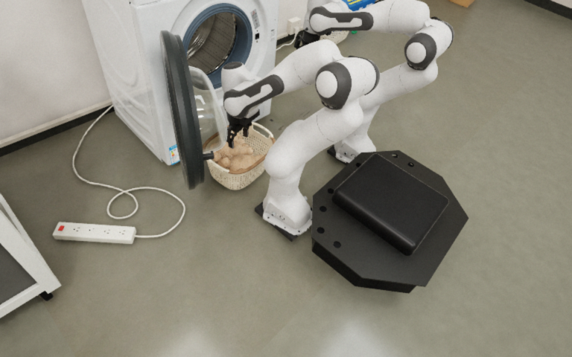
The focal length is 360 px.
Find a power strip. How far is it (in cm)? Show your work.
Location: (74, 230)
Endpoints: (54, 230), (133, 235)
Size in the image = √((133 - 54)² + (235 - 230)²) = 79 px
True size ≈ 27.4 cm
Depth = focal length · true size / size in the image = 360 · 27.4 / 79 = 124.9 cm
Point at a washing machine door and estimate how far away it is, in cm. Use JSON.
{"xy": [208, 134], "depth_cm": 102.0}
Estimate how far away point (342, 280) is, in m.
1.311
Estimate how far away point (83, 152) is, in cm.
155.0
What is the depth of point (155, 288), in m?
1.206
